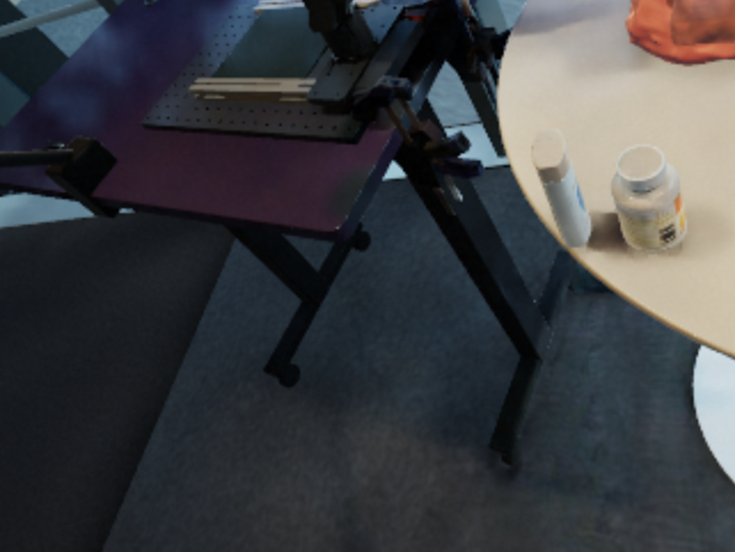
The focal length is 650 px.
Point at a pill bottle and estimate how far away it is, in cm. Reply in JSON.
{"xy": [646, 223], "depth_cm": 54.6}
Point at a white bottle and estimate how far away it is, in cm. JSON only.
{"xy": [562, 202], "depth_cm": 56.5}
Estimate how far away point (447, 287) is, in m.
1.974
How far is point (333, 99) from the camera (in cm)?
85.9
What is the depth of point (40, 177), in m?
1.124
